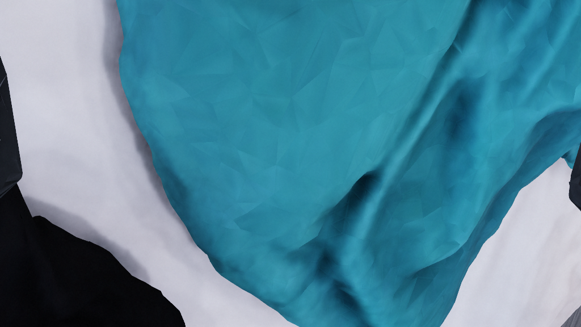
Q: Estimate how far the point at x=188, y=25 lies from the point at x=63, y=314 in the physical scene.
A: 0.078 meters
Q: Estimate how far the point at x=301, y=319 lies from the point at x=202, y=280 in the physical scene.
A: 0.042 meters
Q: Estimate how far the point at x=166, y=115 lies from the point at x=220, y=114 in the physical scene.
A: 0.014 meters
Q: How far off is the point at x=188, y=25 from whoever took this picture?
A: 0.132 meters
